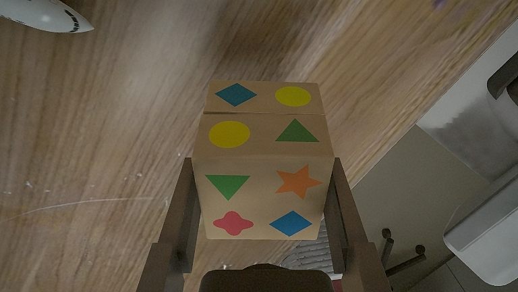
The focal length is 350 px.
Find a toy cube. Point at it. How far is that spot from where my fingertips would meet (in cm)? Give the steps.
Where the fingertips would meet: at (262, 172), depth ~ 14.6 cm
Toy cube: at (266, 164), depth ~ 11.9 cm
Ahead = object depth - fingertip depth = 11.9 - 14.6 = -2.7 cm
Right of the fingertips ~ 0.1 cm
Down from the fingertips ~ -0.5 cm
Total distance = sqrt(ahead**2 + right**2 + down**2) = sqrt((-2.7)**2 + 0.1**2 + (-0.5)**2) = 2.7 cm
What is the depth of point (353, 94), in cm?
24.3
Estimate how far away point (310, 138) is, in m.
0.125
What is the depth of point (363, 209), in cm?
180.1
